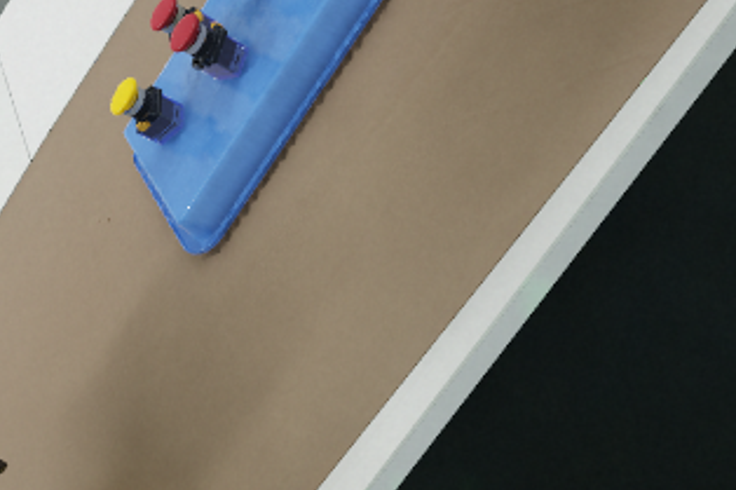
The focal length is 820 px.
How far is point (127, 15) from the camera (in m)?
1.17
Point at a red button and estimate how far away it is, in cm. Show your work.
Pixel: (216, 62)
Endpoints: (173, 31), (243, 62)
Size in pixels = √((243 - 173)² + (62 - 31)²) = 77 px
Physical size ≈ 7.1 cm
Depth = focal length · physical size / size in pixels = 820 · 7.1 / 77 = 75.6 cm
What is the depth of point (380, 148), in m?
0.64
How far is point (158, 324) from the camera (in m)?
0.77
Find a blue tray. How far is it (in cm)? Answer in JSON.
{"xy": [237, 116], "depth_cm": 75.0}
